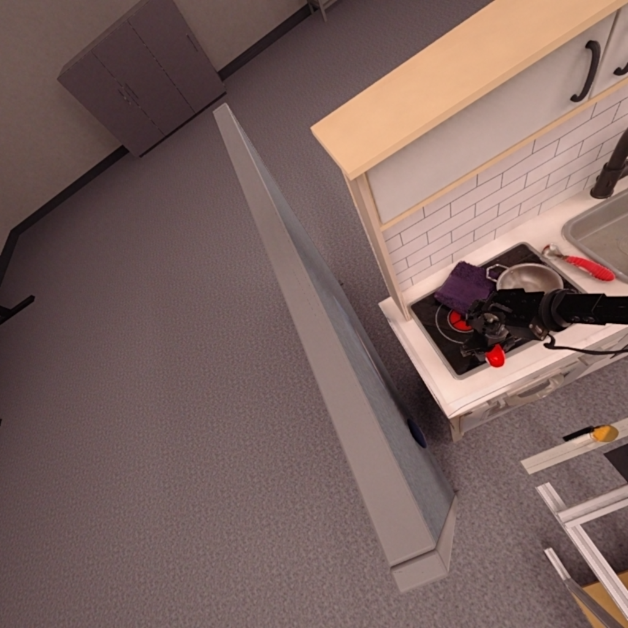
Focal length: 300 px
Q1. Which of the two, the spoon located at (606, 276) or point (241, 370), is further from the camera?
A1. point (241, 370)

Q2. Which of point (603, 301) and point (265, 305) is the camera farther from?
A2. point (265, 305)

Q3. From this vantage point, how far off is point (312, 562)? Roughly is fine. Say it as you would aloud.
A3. one hundred eight centimetres

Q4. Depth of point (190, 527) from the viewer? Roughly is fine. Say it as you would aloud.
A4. one hundred thirty-two centimetres

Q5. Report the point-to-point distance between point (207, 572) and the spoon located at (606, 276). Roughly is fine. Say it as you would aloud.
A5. one hundred sixty-one centimetres

